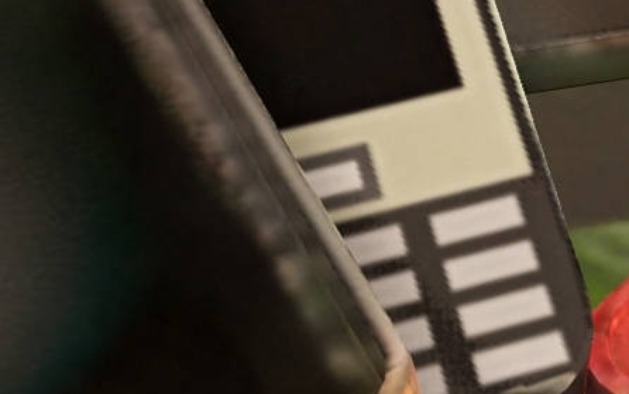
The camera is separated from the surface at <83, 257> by forty-nine centimetres.
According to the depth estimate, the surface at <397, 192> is fifty-one centimetres from the camera.
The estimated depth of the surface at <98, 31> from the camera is fifty-one centimetres.
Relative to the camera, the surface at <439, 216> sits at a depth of fifty centimetres.
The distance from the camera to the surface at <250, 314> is forty-seven centimetres.
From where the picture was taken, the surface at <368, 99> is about fifty-two centimetres away.
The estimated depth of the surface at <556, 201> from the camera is fifty-one centimetres.
